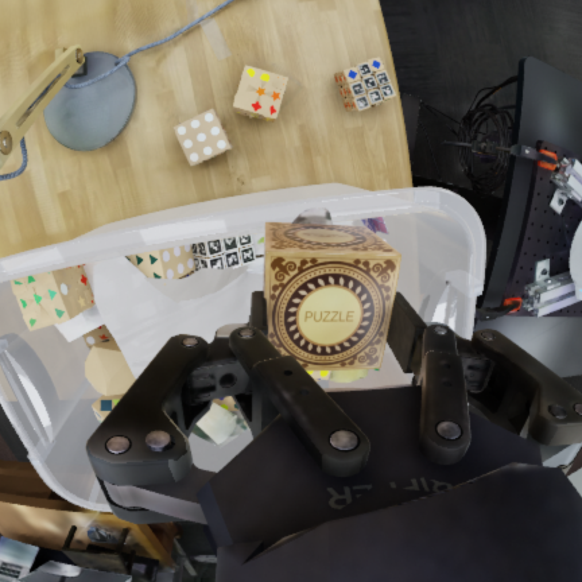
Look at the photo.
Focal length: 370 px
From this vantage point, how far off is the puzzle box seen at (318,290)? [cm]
15.5 cm.
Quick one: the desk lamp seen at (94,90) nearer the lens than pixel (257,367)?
No.
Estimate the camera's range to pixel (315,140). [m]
0.479 m.
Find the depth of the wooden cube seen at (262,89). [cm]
39.4 cm.
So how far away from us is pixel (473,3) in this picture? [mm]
999 mm.
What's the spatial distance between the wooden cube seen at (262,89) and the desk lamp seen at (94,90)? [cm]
23.7 cm.
